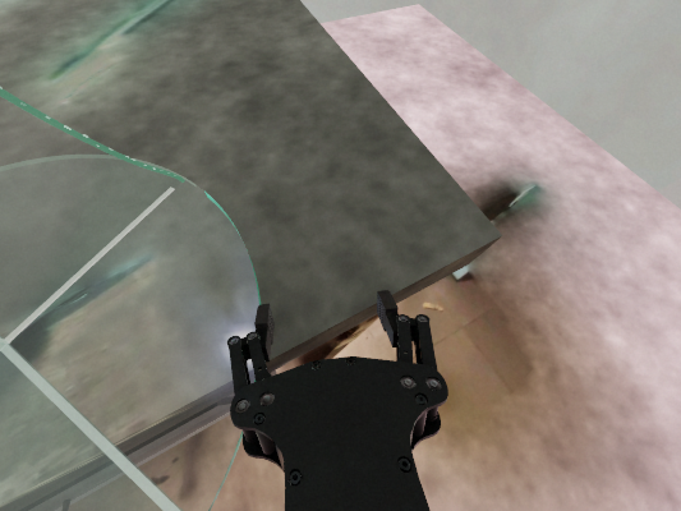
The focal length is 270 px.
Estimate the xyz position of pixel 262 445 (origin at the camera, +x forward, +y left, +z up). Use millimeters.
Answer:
(107, 32, -80)

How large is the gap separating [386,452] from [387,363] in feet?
0.12

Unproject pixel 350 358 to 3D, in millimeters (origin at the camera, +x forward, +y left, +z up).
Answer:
(126, -5, -50)

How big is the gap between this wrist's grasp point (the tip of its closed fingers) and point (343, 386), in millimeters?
64

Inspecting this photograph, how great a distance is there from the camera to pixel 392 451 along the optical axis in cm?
9.3

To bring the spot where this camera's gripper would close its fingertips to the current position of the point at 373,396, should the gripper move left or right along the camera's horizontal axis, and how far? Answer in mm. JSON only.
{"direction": "right", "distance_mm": 24}

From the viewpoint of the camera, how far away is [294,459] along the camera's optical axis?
3.54 inches

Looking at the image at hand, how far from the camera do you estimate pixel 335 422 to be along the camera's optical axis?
0.331 ft

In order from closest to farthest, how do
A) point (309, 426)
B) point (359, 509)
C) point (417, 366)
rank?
point (359, 509)
point (309, 426)
point (417, 366)

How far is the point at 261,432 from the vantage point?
0.323 feet

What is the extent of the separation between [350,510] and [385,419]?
3.0cm

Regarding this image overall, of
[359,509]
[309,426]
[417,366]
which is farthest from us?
[417,366]

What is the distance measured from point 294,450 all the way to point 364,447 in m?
0.03

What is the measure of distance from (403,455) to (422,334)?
0.201 feet

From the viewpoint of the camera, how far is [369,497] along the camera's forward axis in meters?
0.08

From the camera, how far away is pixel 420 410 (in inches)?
4.13

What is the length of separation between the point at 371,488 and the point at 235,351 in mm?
85

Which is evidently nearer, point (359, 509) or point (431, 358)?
point (359, 509)

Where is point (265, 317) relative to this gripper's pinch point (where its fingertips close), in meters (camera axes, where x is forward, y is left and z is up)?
(-0.017, 0.035, -0.002)

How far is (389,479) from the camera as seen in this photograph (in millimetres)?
86

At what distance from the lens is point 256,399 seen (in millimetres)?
109

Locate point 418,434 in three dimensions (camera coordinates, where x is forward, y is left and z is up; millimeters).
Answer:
(117, -33, -78)

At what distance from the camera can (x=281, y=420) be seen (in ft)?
0.33

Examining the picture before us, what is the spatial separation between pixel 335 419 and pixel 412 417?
0.03 m

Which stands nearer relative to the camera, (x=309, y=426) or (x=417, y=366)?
(x=309, y=426)

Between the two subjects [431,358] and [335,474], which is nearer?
[335,474]
